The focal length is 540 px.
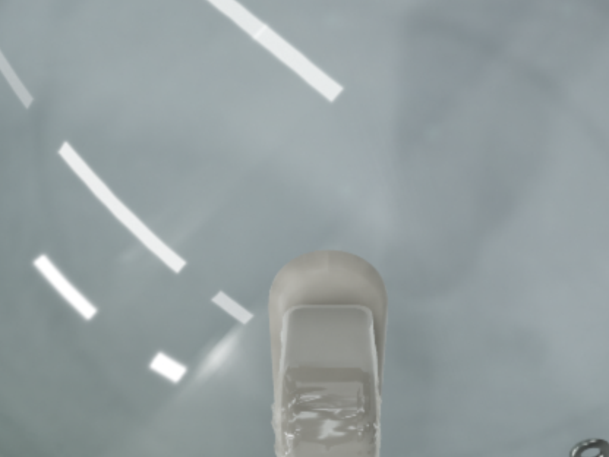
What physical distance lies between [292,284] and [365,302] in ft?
0.062

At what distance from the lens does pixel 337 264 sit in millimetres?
132

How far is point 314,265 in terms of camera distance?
0.132 meters

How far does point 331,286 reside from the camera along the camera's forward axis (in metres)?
0.133

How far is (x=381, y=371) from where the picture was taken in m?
0.148

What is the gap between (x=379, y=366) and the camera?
147 mm

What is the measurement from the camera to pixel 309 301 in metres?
0.135

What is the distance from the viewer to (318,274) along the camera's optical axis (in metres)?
0.132

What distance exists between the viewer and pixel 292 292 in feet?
0.440

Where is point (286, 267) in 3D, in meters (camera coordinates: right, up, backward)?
(-0.004, -0.010, -0.136)

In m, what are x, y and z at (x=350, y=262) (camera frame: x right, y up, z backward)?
(0.011, -0.008, -0.132)

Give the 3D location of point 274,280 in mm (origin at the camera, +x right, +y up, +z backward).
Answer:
(-7, -13, -139)

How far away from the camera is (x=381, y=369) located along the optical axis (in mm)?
148
